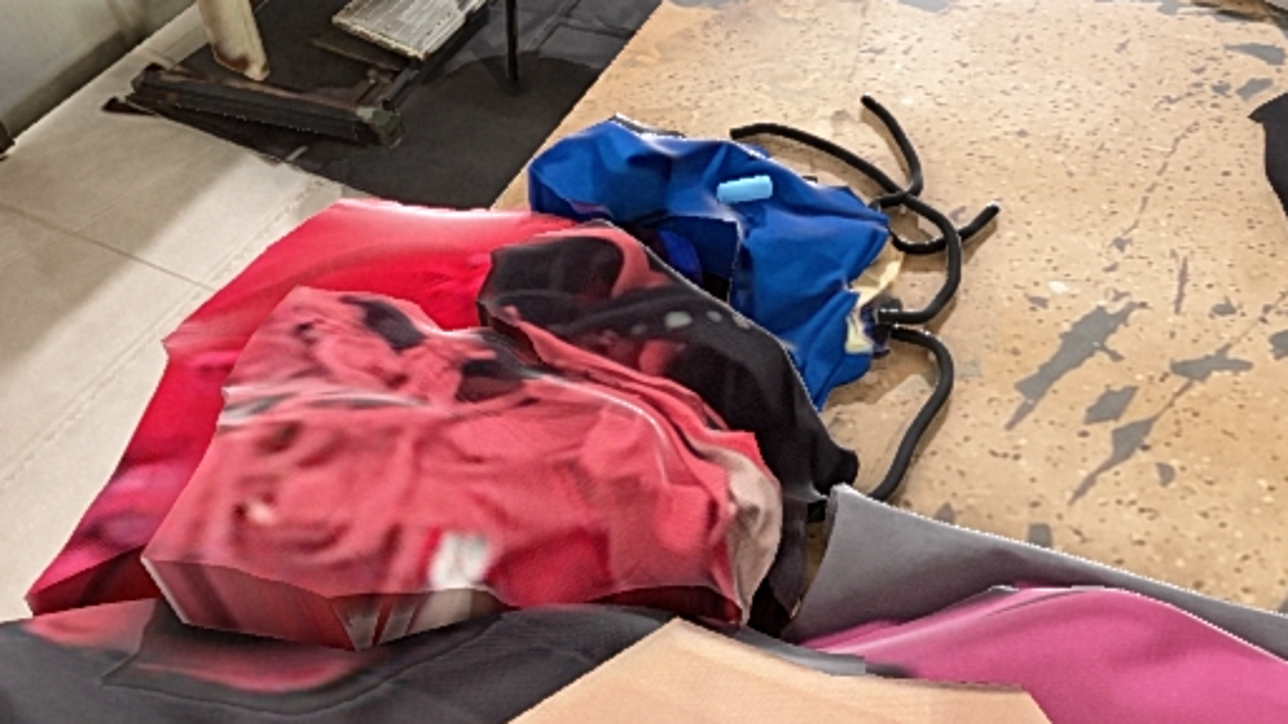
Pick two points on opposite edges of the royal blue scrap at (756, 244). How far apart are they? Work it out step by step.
Physical span ≈ 15.0 cm
Endpoints: (589, 126), (852, 313)
Span in the image = √((852 - 589)² + (313 - 126)²) = 323 px
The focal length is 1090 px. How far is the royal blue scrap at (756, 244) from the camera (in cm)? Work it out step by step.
Depth = focal length × physical span / span in the image = 1090 × 15.0 / 323 = 50.6 cm
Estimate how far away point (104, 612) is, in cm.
33.2
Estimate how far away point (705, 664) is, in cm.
27.6
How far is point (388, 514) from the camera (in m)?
0.31
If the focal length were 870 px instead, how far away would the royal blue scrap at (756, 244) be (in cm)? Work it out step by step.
Depth = focal length × physical span / span in the image = 870 × 15.0 / 323 = 40.4 cm
